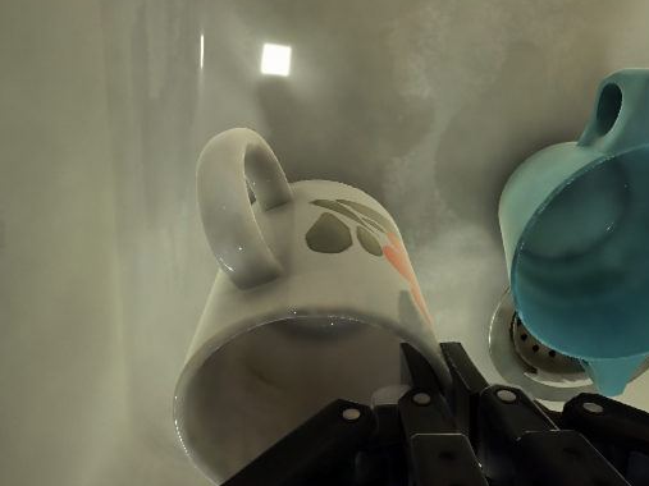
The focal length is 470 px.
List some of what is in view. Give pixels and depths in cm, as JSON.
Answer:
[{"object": "blue cup", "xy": [617, 252], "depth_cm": 23.8}]

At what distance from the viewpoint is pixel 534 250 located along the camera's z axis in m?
0.252

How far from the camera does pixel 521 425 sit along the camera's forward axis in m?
0.104

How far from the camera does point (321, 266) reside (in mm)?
138

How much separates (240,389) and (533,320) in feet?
0.417

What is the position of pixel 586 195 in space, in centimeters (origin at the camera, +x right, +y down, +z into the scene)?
(13.4, -2.4, 23.8)

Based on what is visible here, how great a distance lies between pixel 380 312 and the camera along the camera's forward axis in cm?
12.3

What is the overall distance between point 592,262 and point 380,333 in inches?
4.80

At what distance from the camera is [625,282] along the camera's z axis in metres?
0.227

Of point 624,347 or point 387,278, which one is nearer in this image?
point 387,278

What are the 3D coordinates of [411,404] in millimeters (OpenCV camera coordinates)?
(21, 40, 115)

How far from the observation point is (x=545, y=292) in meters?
0.231

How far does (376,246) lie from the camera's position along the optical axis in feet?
0.531

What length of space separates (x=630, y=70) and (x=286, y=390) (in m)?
0.179

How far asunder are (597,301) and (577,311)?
13 mm

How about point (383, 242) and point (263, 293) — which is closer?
point (263, 293)

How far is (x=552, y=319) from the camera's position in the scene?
0.215m

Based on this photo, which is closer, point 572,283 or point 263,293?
point 263,293
